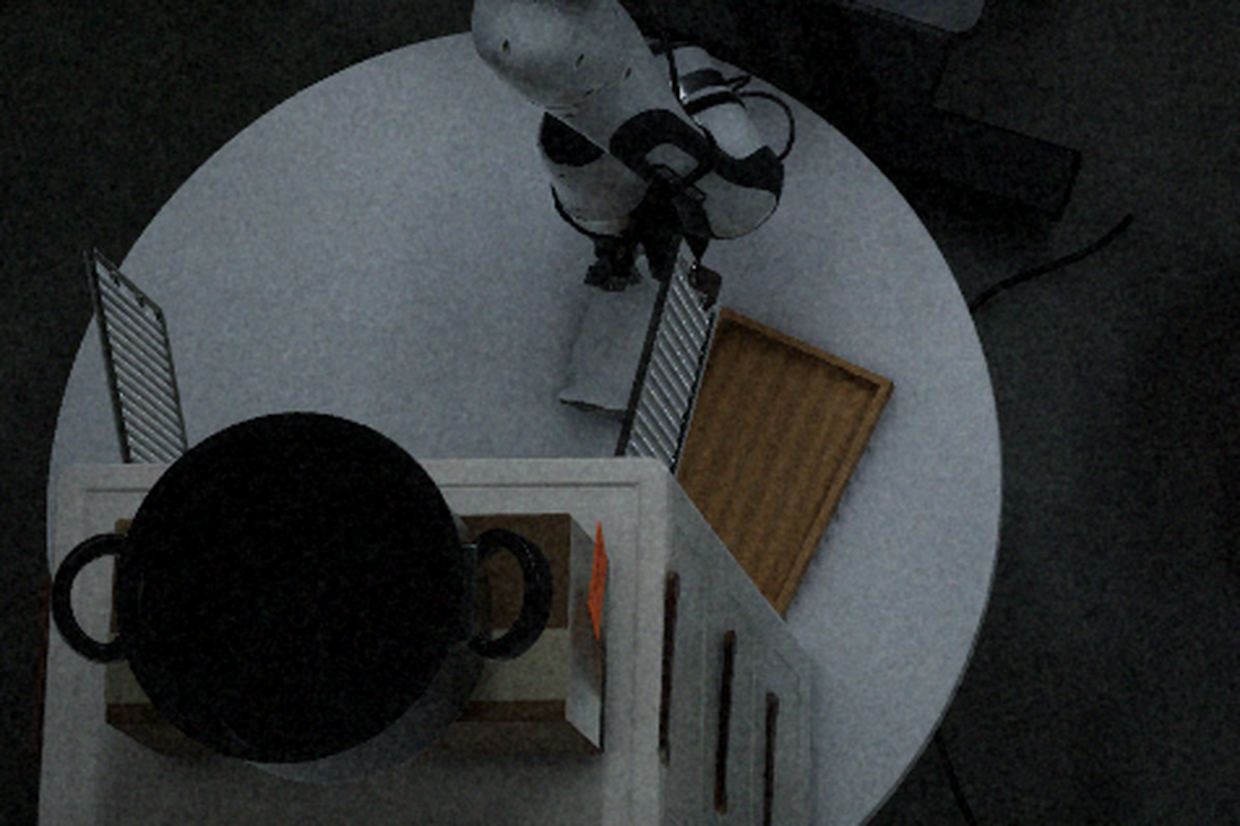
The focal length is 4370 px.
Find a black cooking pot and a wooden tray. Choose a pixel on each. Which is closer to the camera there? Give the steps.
Black cooking pot: at (339, 512), depth ≈ 310.6 cm
Wooden tray: at (785, 595), depth ≈ 401.9 cm
Depths: 310.6 < 401.9
Answer: black cooking pot
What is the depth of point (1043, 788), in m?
4.716
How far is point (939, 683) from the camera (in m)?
4.004
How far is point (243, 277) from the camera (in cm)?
419.5
